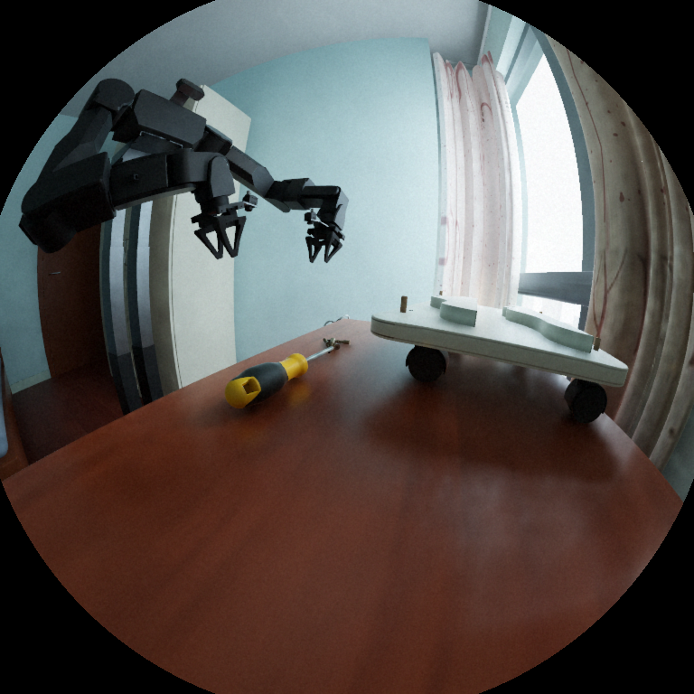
please estimate depth for the wavy panel at [540, 320]
Tell me briefly. Answer: The wavy panel at [540, 320] sits about 10.1 inches away.
distance from camera to the yellow black screwdriver at [257, 388]? Tell me briefly. Answer: The camera is 7.9 inches from the yellow black screwdriver at [257, 388].
Checking: how far is the spot at pixel [497, 339] from my camera right now? Tell me briefly. Answer: Maybe 7.8 inches.
Depth to the spot at pixel [168, 240], please. Tell me briefly. Answer: Looks like 38.3 inches.
Please tell me the depth of the spot at pixel [585, 447] as seen from the camera. Tell me briefly. Answer: About 5.7 inches.
Estimate the depth separation of the spot at pixel [379, 513] relative to the spot at pixel [295, 589]. Tell me briefly. Answer: by 1.8 inches
